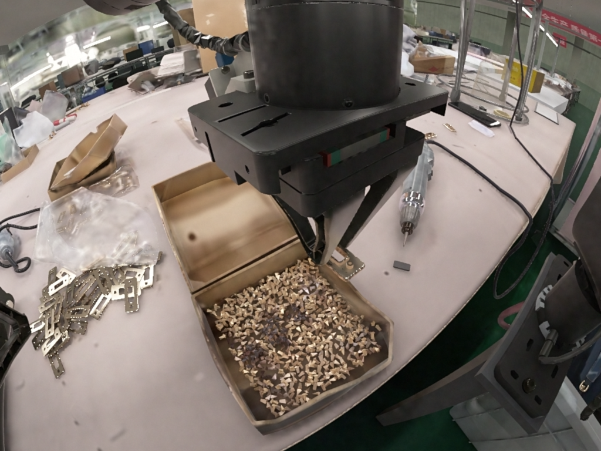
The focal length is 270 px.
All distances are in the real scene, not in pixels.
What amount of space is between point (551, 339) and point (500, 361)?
0.179 feet

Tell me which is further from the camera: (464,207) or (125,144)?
(125,144)

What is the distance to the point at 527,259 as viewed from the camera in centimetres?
112.2

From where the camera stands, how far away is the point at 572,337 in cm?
13.1

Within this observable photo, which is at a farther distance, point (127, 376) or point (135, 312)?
point (135, 312)

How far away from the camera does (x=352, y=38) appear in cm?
6.2

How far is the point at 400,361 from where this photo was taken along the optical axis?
189 mm

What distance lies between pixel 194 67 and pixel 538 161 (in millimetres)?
1218

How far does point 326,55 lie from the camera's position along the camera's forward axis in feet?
0.21

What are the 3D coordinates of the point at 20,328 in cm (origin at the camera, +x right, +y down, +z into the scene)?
(-17.2, 6.3, 9.0)

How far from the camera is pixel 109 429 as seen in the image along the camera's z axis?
0.14 meters

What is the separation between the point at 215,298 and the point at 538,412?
291 millimetres

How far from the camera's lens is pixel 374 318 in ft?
0.65

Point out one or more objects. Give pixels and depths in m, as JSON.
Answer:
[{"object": "small metal plate", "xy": [348, 269], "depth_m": 0.153}, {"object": "box", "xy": [80, 168], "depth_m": 0.339}]

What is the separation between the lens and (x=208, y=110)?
0.09m

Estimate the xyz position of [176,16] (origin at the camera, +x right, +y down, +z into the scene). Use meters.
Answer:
(-0.088, -0.149, 0.135)

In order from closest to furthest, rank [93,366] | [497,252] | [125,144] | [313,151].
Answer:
[313,151] → [93,366] → [497,252] → [125,144]

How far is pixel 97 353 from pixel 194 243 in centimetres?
16.0
